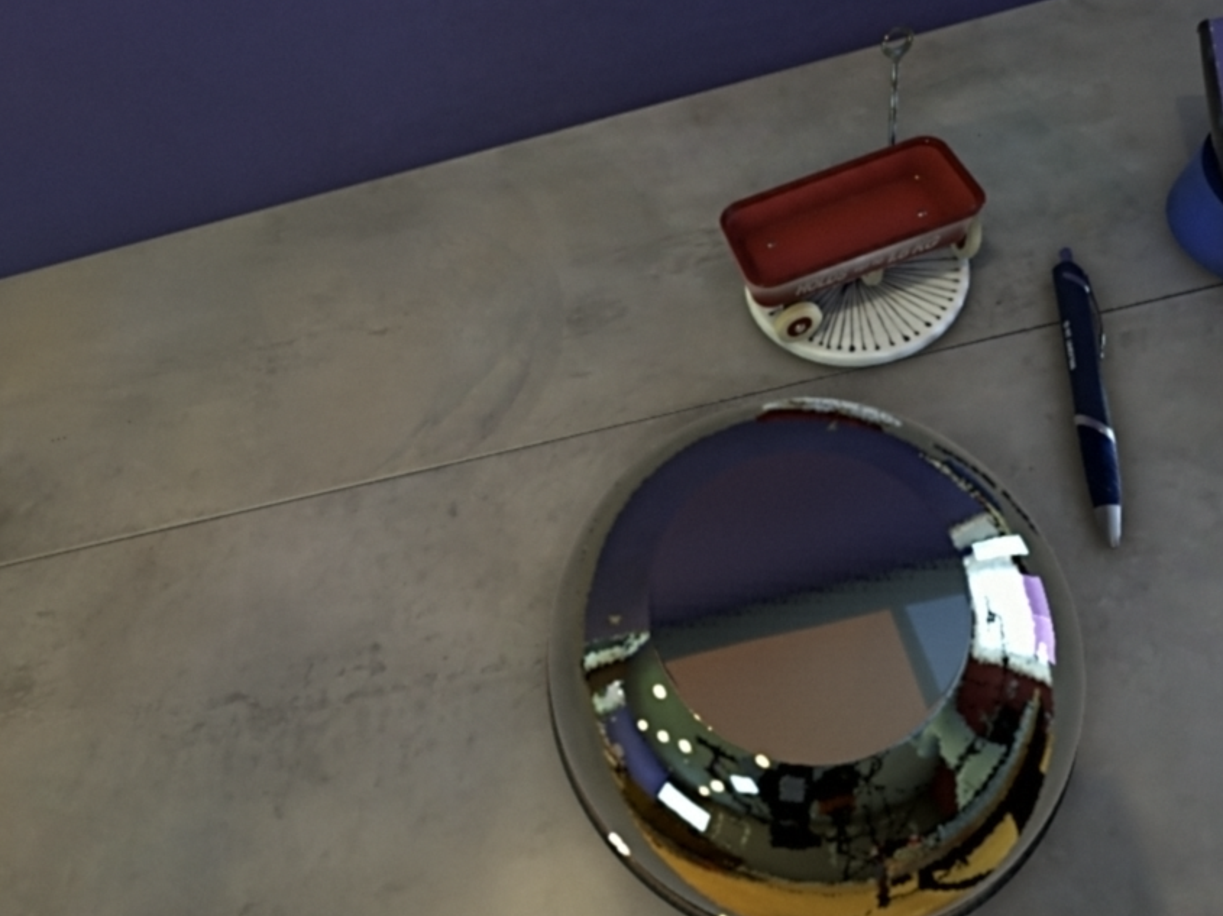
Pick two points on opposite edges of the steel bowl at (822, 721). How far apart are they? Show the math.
True size: about 14.9 cm
Edges: (548, 632), (1082, 721)
Size in the image = sqrt((1082 - 548)^2 + (721 - 632)^2) = 541 px
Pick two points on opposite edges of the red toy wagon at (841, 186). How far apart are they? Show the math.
True size: about 10.0 cm
Edges: (728, 242), (939, 139)
Size in the image = sqrt((939 - 728)^2 + (242 - 139)^2) = 235 px
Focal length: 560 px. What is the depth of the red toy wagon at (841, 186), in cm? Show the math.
Depth = focal length * true size / size in the image = 560 * 10.0 / 235 = 23.8 cm
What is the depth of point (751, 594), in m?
0.147
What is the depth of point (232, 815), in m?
0.221
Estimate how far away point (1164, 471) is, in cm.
22.0
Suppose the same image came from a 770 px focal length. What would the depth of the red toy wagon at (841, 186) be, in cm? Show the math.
Depth = focal length * true size / size in the image = 770 * 10.0 / 235 = 32.8 cm
